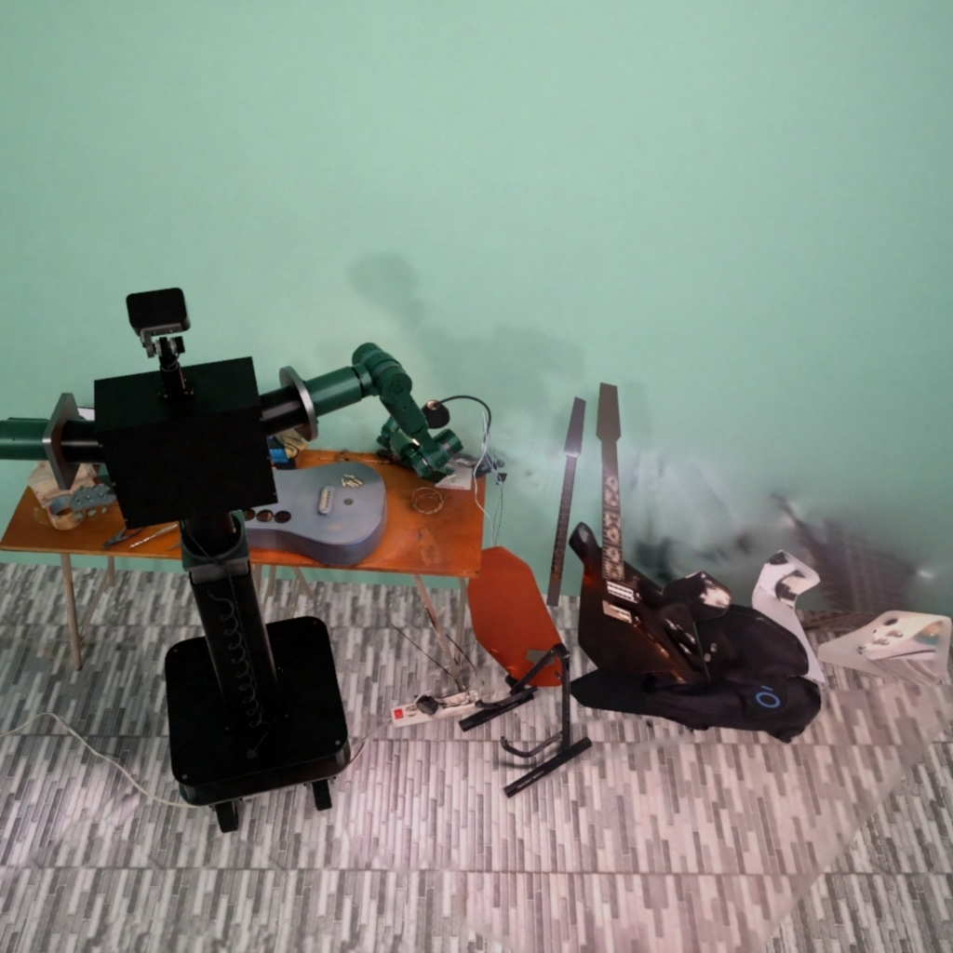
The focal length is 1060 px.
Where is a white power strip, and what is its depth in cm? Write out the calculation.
Position in the image: (409, 717)
Edges: (390, 715), (478, 697)
Size in pixels = sqrt((478 - 390)**2 + (715 - 697)**2) = 90 px
Physical size ~ 27.9 cm
Depth = focal length * physical size / size in pixels = 1060 * 27.9 / 90 = 328.6 cm
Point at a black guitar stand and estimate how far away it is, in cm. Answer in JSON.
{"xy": [491, 709], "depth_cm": 330.4}
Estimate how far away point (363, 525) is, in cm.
288.2
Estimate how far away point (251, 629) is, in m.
2.58
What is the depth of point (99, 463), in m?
2.14
